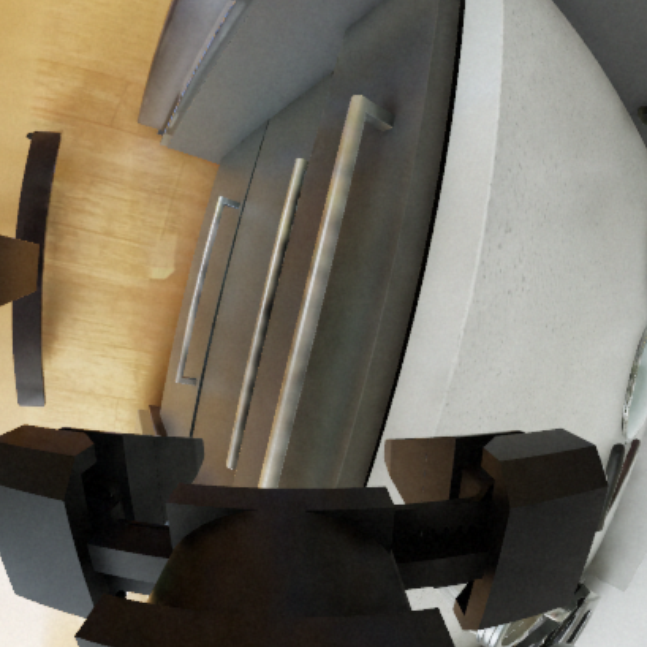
Question: Robot, is point [563, 3] under 70 cm from your finger tips?
Answer: Yep.

Question: by how far is point [552, 19] above or below the gripper axis in the wrist cam image
Roughly is fine.
Answer: Up 31 cm.

Question: The gripper needs to line up with point [552, 19]; what side-to-side move does that take? Roughly is fine.
Answer: Right 21 cm.

Question: By how much should the gripper move forward to bring its tips level with point [552, 19]? Roughly is fine.
Answer: 5 cm.

